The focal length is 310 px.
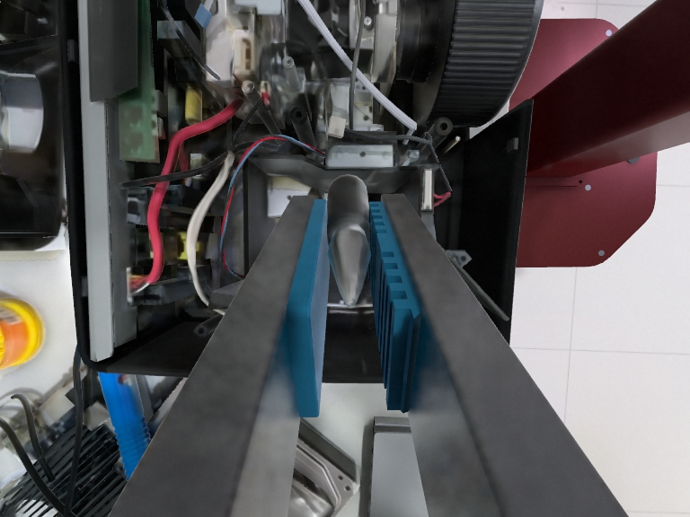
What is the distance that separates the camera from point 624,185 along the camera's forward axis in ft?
2.136

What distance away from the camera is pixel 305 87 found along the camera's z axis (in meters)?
0.187

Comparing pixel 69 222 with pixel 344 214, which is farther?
pixel 69 222

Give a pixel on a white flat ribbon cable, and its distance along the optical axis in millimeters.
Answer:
(409, 123), 174 millimeters

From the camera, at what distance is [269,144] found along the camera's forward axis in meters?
0.197

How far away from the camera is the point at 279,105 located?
0.196m

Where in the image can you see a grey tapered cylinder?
(349, 252)

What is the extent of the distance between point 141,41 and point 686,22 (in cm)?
48.4

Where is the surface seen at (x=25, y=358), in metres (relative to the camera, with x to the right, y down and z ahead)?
(-0.246, 0.077, 0.237)

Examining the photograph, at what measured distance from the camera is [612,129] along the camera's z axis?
395mm

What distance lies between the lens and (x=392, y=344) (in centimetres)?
4.2

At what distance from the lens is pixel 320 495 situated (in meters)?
0.219

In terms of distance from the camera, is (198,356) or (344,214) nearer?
(344,214)

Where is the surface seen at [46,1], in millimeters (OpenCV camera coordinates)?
(-217, -187, 224)

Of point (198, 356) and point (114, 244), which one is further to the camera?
point (198, 356)

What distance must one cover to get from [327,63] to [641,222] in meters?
0.799

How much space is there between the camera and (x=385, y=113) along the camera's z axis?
0.747 feet

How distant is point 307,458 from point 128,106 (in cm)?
24.6
